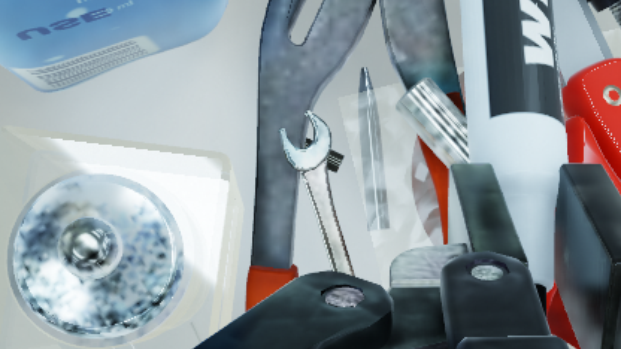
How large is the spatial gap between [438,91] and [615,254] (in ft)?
0.303

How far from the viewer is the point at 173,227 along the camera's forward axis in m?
0.168

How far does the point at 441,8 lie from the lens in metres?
0.235

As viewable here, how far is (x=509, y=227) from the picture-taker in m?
0.145

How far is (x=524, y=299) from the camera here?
0.120 meters

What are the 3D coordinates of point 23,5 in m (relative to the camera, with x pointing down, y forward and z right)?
(-0.029, 0.179, -0.049)

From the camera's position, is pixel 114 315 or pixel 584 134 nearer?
pixel 114 315

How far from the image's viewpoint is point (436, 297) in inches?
5.23

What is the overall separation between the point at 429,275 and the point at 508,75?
0.052 meters

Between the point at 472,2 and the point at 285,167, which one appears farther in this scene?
the point at 285,167

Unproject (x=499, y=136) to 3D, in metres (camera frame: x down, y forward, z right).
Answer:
(-0.007, 0.171, 0.032)

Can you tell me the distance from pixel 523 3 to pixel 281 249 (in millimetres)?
85

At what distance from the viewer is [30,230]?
166 mm

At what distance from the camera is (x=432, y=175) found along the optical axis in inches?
9.14

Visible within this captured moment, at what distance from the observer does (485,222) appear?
0.147m

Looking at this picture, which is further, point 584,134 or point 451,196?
point 584,134

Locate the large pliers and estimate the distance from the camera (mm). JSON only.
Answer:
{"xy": [417, 41], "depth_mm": 235}
